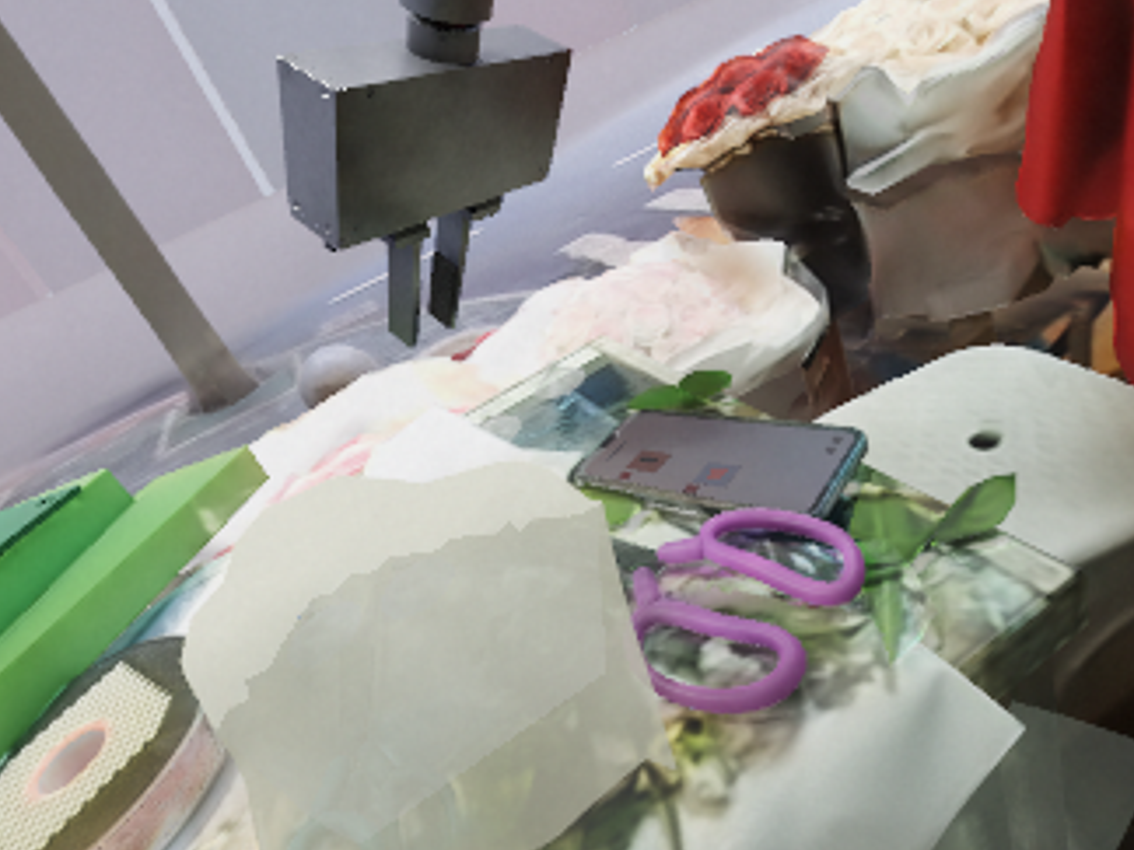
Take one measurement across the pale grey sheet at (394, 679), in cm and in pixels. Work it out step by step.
Real size ≈ 18.4 cm
Opposite edges: (214, 730), (629, 615)
Size in pixels = sqrt((629 - 214)^2 + (730 - 615)^2) = 431 px
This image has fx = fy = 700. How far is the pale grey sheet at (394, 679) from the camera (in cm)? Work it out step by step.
Distance from the camera = focal length * real size / size in pixels = 700 * 18.4 / 431 = 29.9 cm
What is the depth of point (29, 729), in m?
0.383
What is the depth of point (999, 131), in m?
0.894
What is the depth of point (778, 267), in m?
0.880
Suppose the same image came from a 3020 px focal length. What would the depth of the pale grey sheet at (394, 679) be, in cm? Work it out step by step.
Distance from the camera = focal length * real size / size in pixels = 3020 * 18.4 / 431 = 128.9 cm
